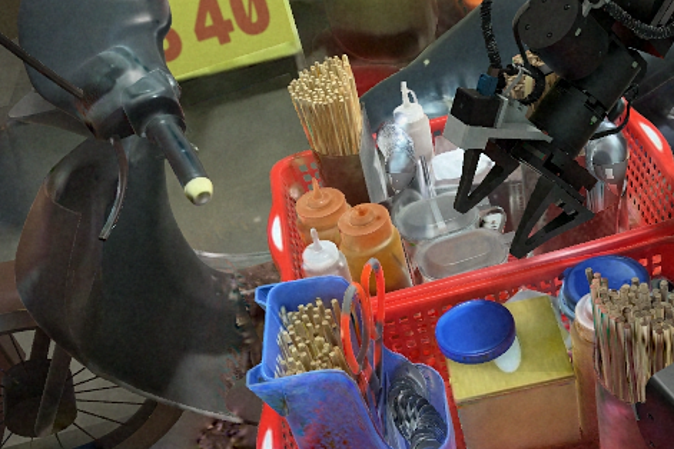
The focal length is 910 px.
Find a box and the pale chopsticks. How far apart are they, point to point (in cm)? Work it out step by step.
Box: pixel (541, 413), depth ≈ 88.3 cm
Pale chopsticks: pixel (316, 100), depth ≈ 99.8 cm
Offset across the image ≈ 40.4 cm
Depth offset = 99.8 − 88.3 = 11.5 cm
Distance = √(offset across the image² + depth offset²) = √(40.4² + 11.5²) = 42.0 cm
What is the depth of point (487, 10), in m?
0.72
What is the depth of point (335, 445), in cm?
71.2
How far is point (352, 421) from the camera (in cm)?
69.4
